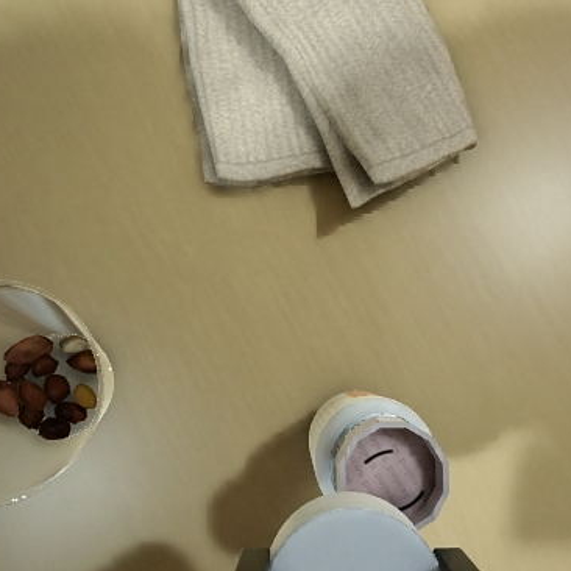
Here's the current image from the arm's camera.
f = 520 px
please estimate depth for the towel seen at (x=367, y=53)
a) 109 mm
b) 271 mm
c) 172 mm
b

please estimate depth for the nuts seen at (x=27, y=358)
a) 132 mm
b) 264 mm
b

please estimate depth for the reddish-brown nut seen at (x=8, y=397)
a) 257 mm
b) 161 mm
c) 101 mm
a

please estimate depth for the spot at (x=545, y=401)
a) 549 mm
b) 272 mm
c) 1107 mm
b

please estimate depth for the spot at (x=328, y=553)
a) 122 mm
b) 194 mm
a

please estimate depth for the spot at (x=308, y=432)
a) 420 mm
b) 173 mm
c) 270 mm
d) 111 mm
c

